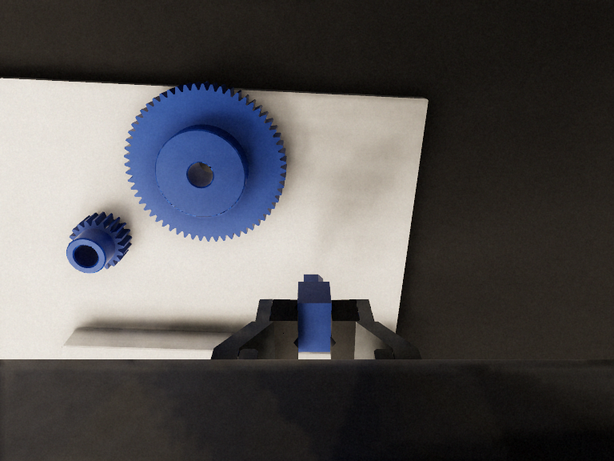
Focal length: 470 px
> Where does the large blue toothed disc at column 171, row 132 sit laterally compared with the fingertips?
2.1 inches to the left
> Left or right: which way must the jaws travel to line up with the small blue gear?
left
> How far above or below the gripper's pointing line does the small blue gear sit in the in-hand camera?
0.9 inches up
> Identify whether the end effector should move up or down in the wrist image to point at the large blue toothed disc at column 171, row 132.
up
